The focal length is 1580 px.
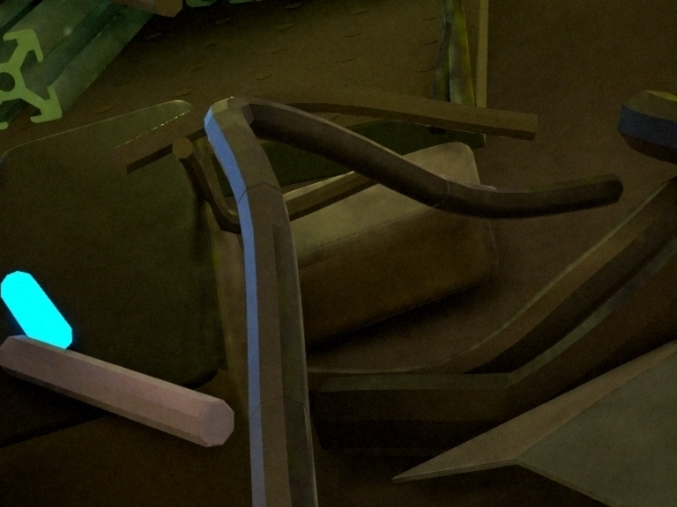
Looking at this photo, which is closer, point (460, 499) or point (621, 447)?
point (621, 447)

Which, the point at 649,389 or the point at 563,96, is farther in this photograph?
the point at 563,96

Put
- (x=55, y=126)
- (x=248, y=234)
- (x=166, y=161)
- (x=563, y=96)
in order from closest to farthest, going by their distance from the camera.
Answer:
(x=248, y=234), (x=166, y=161), (x=563, y=96), (x=55, y=126)

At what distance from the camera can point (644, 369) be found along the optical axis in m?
0.228

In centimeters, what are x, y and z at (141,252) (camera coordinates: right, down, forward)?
(-3.2, 0.0, 25.8)

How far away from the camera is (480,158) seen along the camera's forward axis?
0.401 m

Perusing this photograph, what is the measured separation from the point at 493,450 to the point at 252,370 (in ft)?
0.259

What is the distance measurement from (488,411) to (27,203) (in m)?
0.097

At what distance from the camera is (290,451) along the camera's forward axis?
5.73 inches

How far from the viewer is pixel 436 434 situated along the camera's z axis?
0.261 meters

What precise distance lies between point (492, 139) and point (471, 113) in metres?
0.131

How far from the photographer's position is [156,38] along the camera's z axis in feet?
1.792

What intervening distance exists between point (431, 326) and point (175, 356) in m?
0.111

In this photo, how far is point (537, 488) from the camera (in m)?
0.259

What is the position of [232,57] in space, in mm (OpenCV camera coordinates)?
(-34, -62, 499)

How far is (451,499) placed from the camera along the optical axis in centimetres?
26.2

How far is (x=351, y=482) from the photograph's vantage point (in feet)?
0.901

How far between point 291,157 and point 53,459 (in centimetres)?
21.4

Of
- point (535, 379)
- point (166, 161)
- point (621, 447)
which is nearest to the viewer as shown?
point (621, 447)

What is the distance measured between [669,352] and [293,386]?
0.093 m

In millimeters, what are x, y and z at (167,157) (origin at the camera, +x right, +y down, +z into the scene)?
(-32, -18, 298)

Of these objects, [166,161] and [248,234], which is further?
[166,161]

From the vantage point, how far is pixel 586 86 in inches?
16.97
